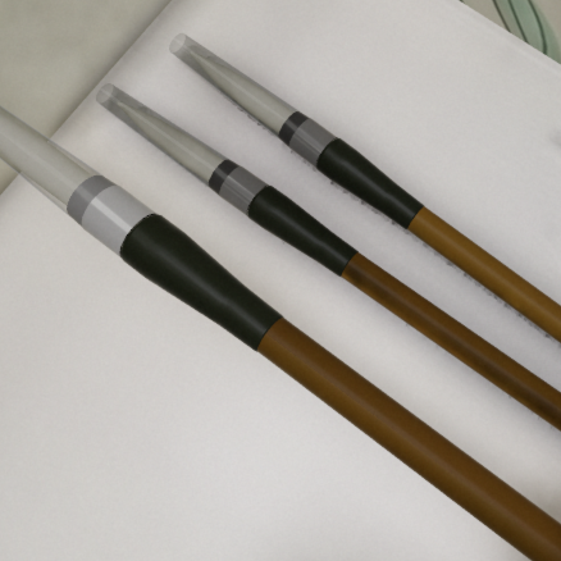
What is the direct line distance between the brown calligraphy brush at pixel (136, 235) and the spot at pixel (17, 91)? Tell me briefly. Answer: Around 83 mm, point to point.
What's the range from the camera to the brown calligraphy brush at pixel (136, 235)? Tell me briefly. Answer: Estimated at 140 mm.
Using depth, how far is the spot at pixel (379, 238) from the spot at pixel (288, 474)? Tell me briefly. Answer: About 64 mm, straight-line.
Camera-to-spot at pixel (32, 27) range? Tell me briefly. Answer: Looks like 191 mm.
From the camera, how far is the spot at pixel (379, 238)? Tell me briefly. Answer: Maybe 209 mm.
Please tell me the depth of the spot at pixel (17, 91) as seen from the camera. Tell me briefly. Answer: About 201 mm.
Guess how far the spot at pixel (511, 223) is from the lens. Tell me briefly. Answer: About 206 mm.
